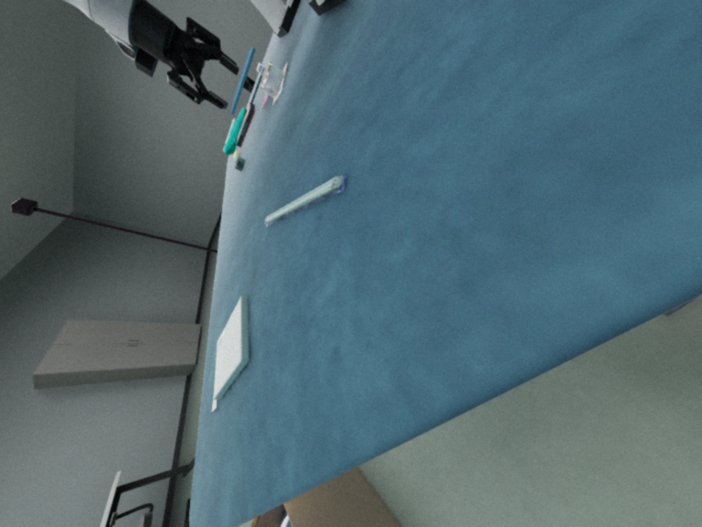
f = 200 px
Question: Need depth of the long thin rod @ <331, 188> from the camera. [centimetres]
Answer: 18.0

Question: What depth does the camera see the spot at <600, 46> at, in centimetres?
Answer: 7.2

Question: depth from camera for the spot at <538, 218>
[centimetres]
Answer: 7.3

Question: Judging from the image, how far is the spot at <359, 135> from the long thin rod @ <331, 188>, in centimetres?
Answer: 5.1

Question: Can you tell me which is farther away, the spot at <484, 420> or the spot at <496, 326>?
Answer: spot at <484, 420>

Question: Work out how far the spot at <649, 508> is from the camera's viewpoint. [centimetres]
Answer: 41.0

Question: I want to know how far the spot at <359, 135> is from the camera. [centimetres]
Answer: 17.6

